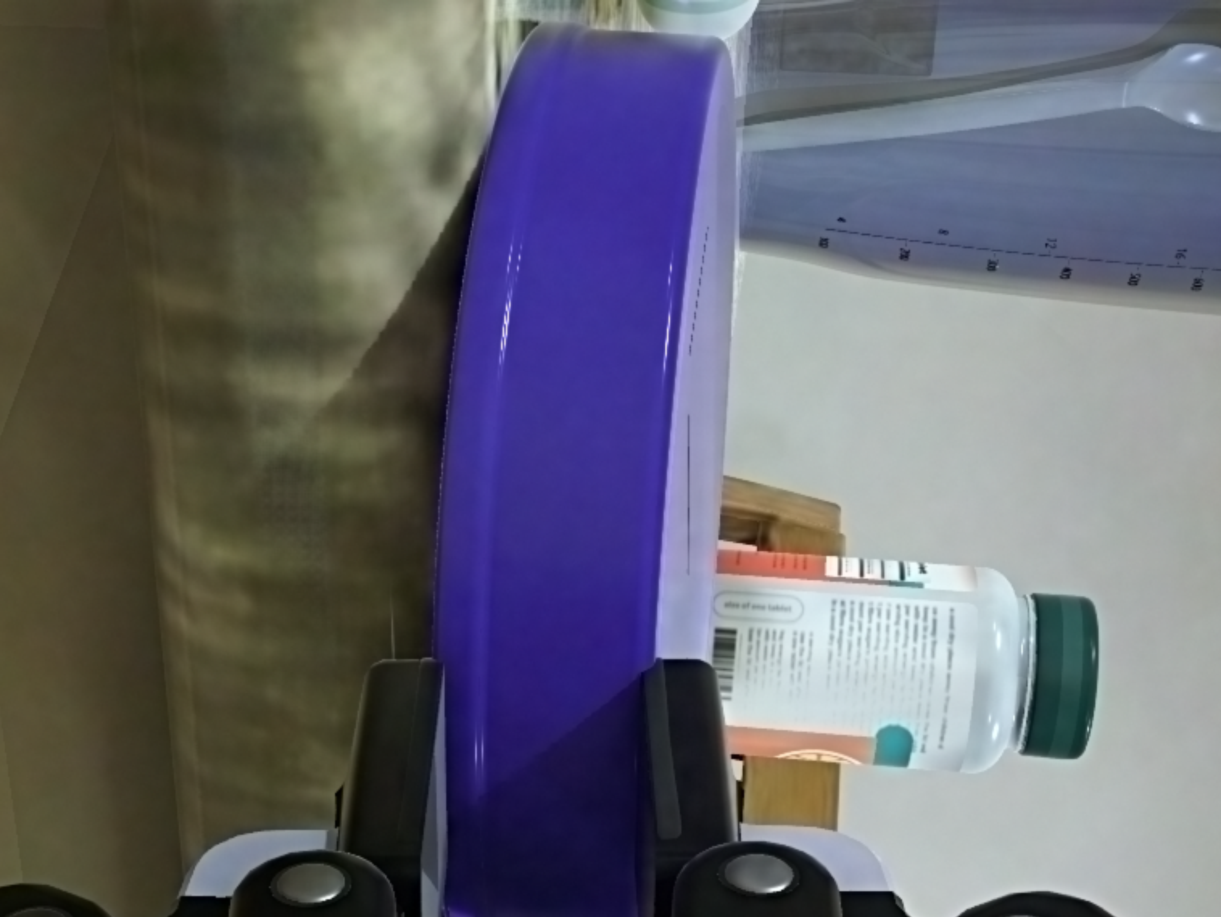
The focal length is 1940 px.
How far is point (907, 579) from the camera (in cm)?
46.3
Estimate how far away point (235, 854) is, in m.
0.154
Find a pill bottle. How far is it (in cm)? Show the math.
Location: (851, 619)
Endpoints: (864, 765), (880, 559)
Apparent span = √((880 − 864)² + (765 − 559)²) = 207 px
Actual span ≈ 5.0 cm
Depth = focal length × actual span / apparent span = 1940 × 5.0 / 207 = 46.9 cm
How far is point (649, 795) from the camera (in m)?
0.159
